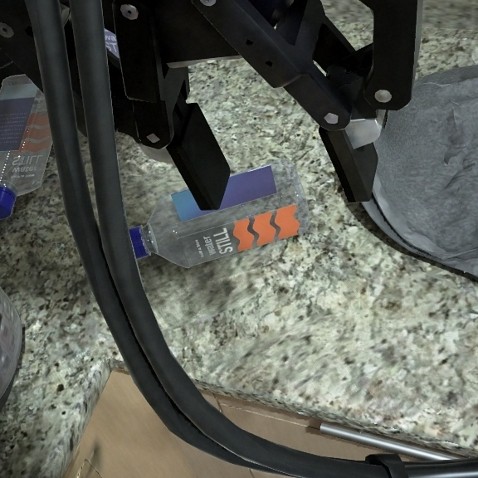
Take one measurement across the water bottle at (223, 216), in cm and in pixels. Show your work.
Actual size ≈ 16.3 cm
Edges: (142, 241), (304, 192)
Size in the image = √((304 - 142)² + (241 - 192)²) = 169 px
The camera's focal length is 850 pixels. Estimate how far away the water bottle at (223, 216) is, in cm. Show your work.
Depth = focal length × actual size / size in the image = 850 × 16.3 / 169 = 82.0 cm
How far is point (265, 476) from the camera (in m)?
1.072
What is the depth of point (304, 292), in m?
0.798
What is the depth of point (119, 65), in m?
0.304
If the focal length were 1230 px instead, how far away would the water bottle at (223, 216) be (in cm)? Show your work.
Depth = focal length × actual size / size in the image = 1230 × 16.3 / 169 = 118.6 cm
